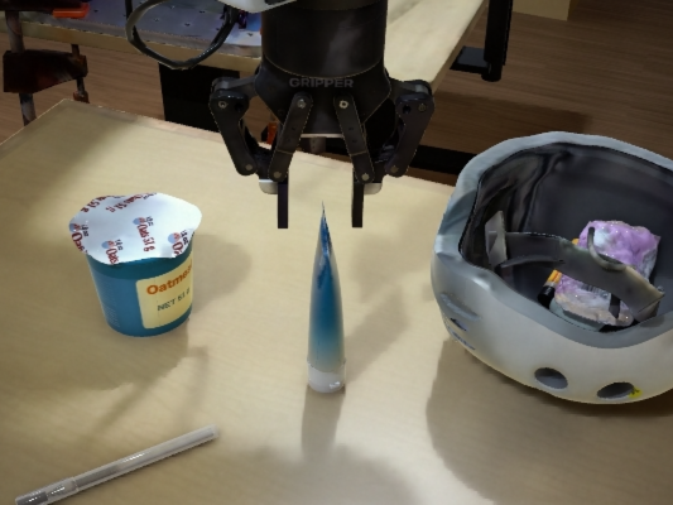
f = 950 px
camera range to the blue tube at <323, 297>:
64.0 cm
closer one (pixel <335, 340>, the bike helmet at <532, 225>):
pixel <335, 340>
pixel <335, 340> ↔ the blue tube at <323, 297> distance:
4.5 cm
deeper of pixel <489, 53> and pixel <157, 357>:
pixel <489, 53>
pixel <489, 191> camera depth:
74.7 cm
